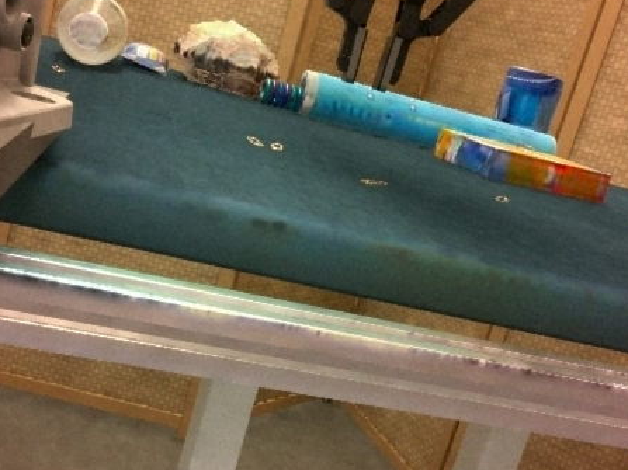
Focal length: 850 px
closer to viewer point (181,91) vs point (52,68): point (52,68)
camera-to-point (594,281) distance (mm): 409
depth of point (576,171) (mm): 810
